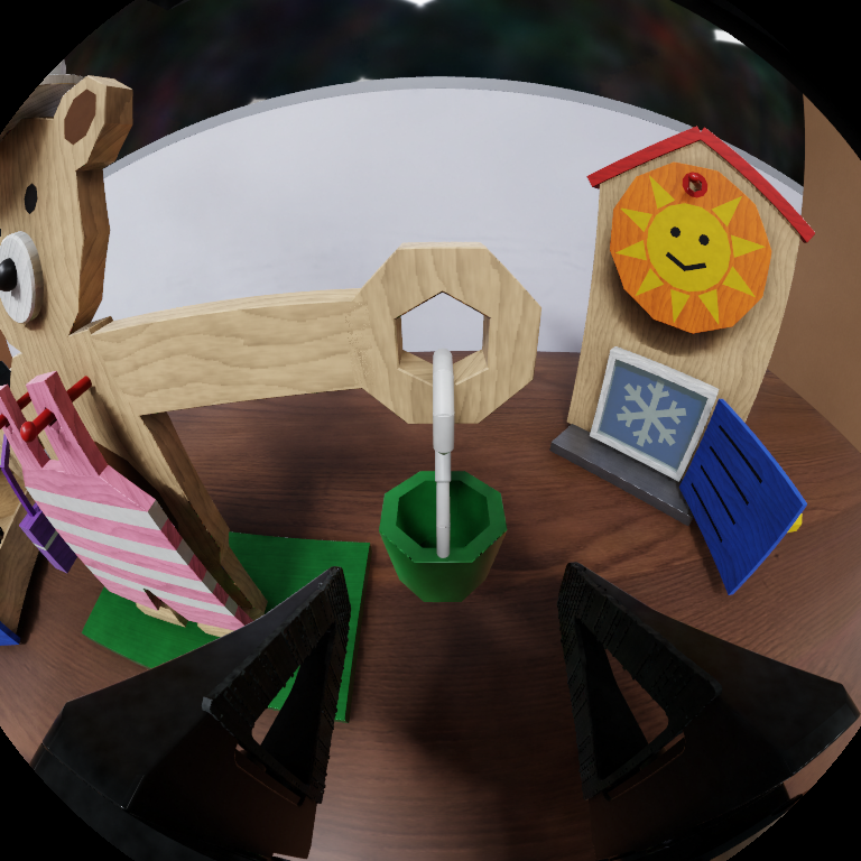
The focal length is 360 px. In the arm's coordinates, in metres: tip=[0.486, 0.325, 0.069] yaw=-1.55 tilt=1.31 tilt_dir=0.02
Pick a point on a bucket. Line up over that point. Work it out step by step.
Bucket: at (441, 527)
Where the gripper would land: (447, 684)
Gap right in the picture ≈ -0.004 m
Gap up in the picture ≈ 0.017 m
Picture right, in the arm's axes = (cos(yaw), sin(yaw)) = (cos(-1.55), sin(-1.55)) = (0.021, -1.000)
Picture up, in the arm's axes = (-sin(yaw), cos(yaw)) = (1.000, 0.021)
Move = gap right · picture right + gap up · picture up = -0.004 · (0.021, -1.000) + 0.017 · (1.000, 0.021) = (0.017, 0.004) m
New position = tip + move = (0.486, 0.325) + (0.017, 0.004) = (0.503, 0.329) m
Length of the move = √(0.017² + 0.004²) = 0.017 m
Lined up already (within 0.02 m)? 0.017 < 0.02, so yes
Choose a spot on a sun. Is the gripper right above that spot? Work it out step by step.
Sun: at (675, 252)
Where the gripper would land: (447, 684)
Gap right in the picture ≈ 0.149 m
Gap up in the picture ≈ 0.164 m
Picture right, in the arm's axes = (cos(yaw), sin(yaw)) = (cos(-1.55), sin(-1.55)) = (0.021, -1.000)
Picture up, in the arm's axes = (-sin(yaw), cos(yaw)) = (1.000, 0.021)
Move = gap right · picture right + gap up · picture up = 0.149 · (0.021, -1.000) + 0.164 · (1.000, 0.021) = (0.167, -0.146) m
New position = tip + move = (0.486, 0.325) + (0.167, -0.146) = (0.653, 0.179) m
Length of the move = √(0.167² + (-0.146)²) = 0.222 m
Lined up (within 0.02 m)? 0.222 ≥ 0.02, so no
